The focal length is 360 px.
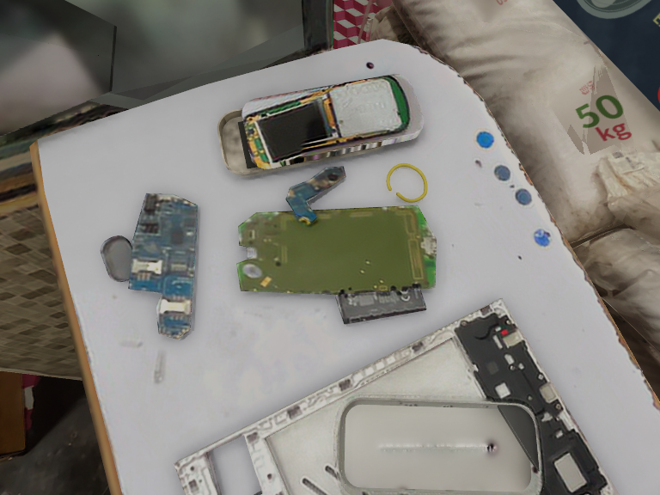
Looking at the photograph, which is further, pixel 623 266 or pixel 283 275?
pixel 623 266

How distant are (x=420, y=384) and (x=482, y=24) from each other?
0.784 meters

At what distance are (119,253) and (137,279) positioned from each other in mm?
23

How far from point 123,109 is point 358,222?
0.682 ft

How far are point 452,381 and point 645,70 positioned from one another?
61.1cm

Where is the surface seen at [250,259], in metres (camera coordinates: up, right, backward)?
(-0.007, -0.049, -0.225)

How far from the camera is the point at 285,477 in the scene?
0.200 metres

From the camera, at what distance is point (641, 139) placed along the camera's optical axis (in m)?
0.551

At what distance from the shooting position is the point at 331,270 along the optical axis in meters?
0.225

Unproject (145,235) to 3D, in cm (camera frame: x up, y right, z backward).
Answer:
(0.8, -11.5, -22.7)

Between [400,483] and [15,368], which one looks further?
[15,368]

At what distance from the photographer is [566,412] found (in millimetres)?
210

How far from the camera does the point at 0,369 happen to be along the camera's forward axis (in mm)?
485

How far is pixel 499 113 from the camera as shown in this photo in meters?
0.709

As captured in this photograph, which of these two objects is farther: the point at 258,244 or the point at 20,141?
the point at 20,141

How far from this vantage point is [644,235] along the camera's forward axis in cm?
55.7

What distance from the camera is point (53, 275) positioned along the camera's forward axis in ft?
1.113
